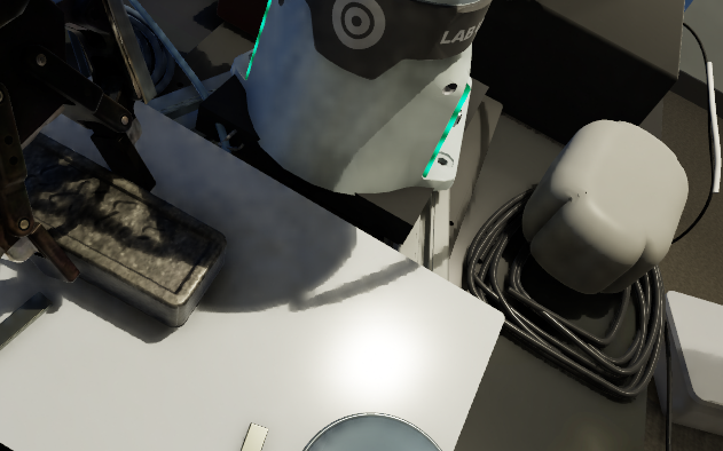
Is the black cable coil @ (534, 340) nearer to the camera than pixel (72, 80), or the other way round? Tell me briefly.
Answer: Pixel (72, 80), I think.
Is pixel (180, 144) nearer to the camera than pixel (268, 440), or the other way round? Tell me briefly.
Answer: Pixel (268, 440), I think.
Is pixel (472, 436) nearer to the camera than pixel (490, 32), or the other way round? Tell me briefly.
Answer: Pixel (472, 436), I think.
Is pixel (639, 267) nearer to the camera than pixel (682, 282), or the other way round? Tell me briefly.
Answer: Pixel (639, 267), I think.
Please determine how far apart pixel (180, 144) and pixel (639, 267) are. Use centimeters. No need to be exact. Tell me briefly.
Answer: It's about 35 cm.
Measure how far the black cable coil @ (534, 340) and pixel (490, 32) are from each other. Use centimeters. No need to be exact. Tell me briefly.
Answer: I'd say 31 cm.
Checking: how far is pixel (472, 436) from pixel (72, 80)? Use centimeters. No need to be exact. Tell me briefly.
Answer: It comes to 32 cm.
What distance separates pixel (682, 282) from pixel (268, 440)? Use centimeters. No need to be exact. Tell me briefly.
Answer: About 184 cm, straight-line.
